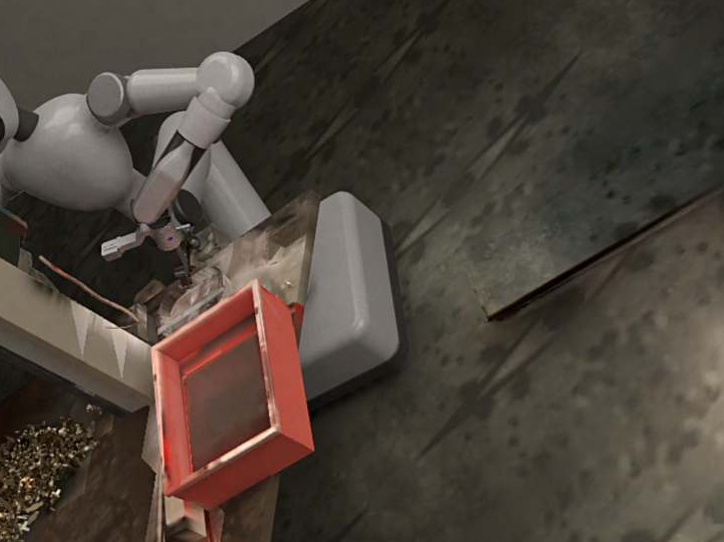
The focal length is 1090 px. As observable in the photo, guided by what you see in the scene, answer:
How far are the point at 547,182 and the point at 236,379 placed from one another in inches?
51.77

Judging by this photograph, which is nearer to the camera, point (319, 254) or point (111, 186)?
point (111, 186)

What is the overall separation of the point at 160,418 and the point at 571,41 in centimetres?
190.7

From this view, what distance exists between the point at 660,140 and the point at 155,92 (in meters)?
1.453

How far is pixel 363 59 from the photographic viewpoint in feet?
13.572

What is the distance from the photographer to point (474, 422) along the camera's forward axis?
9.863 feet

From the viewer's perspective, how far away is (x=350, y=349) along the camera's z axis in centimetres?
309.6

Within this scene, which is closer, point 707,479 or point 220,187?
point 707,479

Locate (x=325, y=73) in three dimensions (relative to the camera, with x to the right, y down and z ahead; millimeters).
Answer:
(-142, -771, 4246)

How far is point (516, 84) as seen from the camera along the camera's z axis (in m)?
3.554

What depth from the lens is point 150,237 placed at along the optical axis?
2892 mm

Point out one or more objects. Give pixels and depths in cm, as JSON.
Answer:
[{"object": "red crate", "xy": [244, 439], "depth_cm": 226.6}]

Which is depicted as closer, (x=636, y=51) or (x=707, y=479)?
(x=707, y=479)

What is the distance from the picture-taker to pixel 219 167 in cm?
310.7

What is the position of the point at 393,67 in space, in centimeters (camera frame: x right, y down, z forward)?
(11.5, -74.9, 399.9)

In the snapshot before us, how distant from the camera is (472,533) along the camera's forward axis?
284.0cm

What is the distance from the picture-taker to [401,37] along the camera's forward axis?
405.6 centimetres

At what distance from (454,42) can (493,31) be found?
0.532ft
